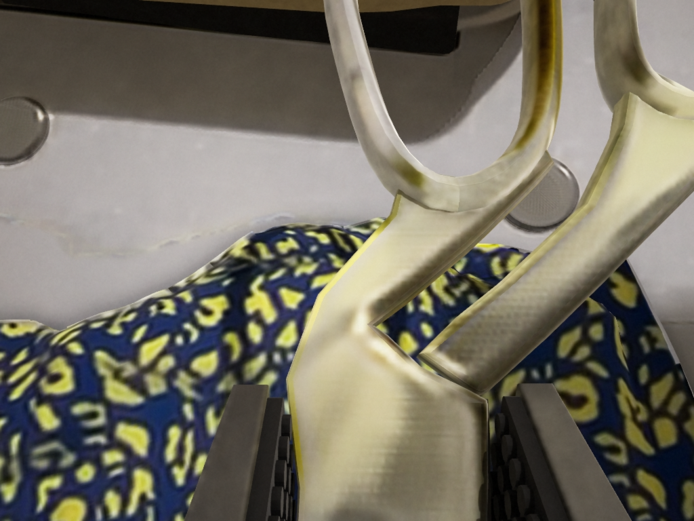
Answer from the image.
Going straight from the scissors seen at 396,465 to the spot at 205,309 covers 11 cm.
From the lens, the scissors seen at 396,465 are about 8 cm away.
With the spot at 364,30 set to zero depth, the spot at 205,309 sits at -6 cm.
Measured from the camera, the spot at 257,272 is 18 cm away.
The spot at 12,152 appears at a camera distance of 22 cm.
